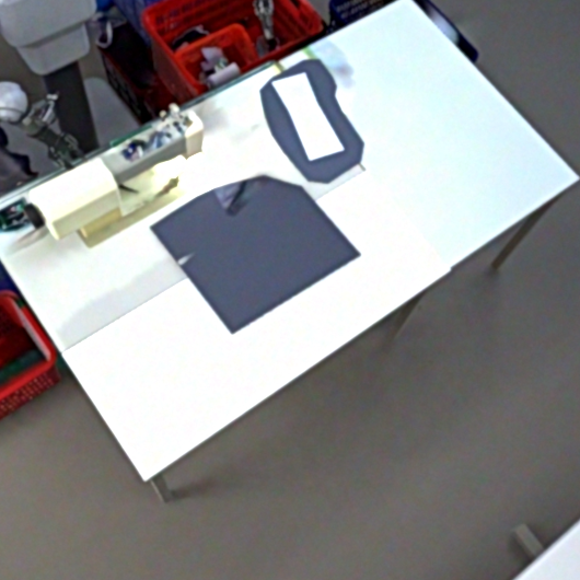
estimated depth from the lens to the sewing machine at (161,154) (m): 2.11
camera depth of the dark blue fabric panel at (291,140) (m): 2.40
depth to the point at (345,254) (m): 2.24
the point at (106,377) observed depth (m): 2.03
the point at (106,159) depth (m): 2.05
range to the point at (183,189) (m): 2.29
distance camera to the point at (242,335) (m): 2.12
